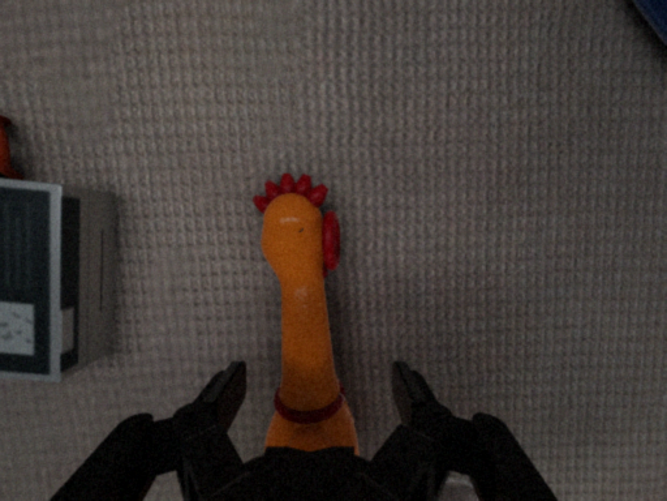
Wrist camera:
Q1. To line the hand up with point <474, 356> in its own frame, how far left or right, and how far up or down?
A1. The in-plane displacement from the gripper axis to point <474, 356> amounts to 12.4 centimeters to the right and 1.9 centimeters down.

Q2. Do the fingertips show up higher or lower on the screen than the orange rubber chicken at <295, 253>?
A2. In the shot, the fingertips appear lower than the orange rubber chicken at <295, 253>.

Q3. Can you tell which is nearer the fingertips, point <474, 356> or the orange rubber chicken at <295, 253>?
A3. The answer is the orange rubber chicken at <295, 253>.

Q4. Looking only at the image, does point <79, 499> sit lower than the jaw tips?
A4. Yes.

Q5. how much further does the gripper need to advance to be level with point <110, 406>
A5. Close to 4.6 centimeters.

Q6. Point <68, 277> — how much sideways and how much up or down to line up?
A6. Move 15.7 centimeters to the left and 5.5 centimeters up to align with point <68, 277>.

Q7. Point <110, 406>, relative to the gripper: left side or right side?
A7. I'd say left.

